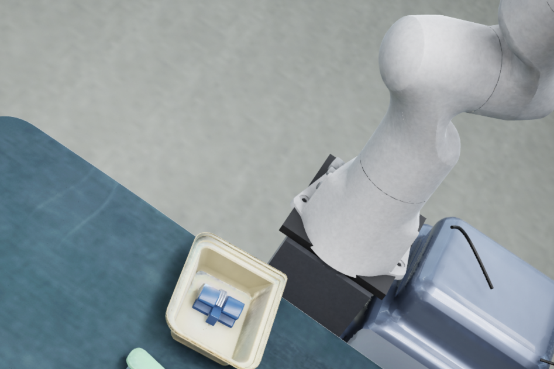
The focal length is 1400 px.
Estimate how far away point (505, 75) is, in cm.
169.9
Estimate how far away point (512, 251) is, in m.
3.416
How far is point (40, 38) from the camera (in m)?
3.214
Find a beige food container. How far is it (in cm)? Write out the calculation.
Position in the image: (227, 265)
Edges: (176, 283), (273, 321)
Span in pixels = sqrt((273 - 176)**2 + (321 - 283)**2) = 104 px
Physical span ~ 13.2 cm
Distance from the camera = focal length * physical span / span in pixels = 1400 * 13.2 / 104 = 177.7 cm
